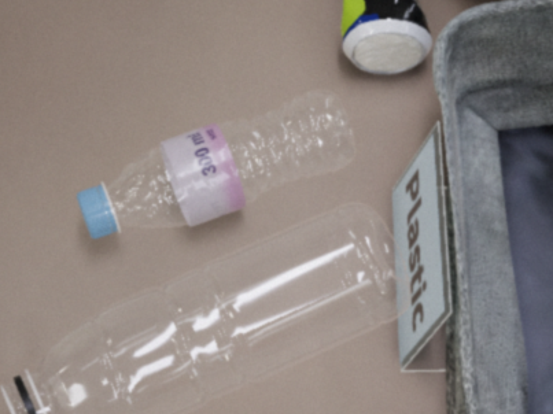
Prompt: If I'm looking through this camera, how far away is the plastic sign at (415, 210) (millimetres)?
Response: 893mm

Prompt: Give me the depth of pixel (513, 156). (in millimetres)
Response: 947mm

Prompt: If I'm looking through this camera, how far away is the small can at (371, 26) (millimetres)?
Response: 943mm

Prompt: Which of pixel (179, 88) and pixel (467, 348) is at the front, depth-wise?
Response: pixel (467, 348)

Prompt: Depth to the clear plastic bottle at (239, 154), please. (in millimetres)
Response: 901mm

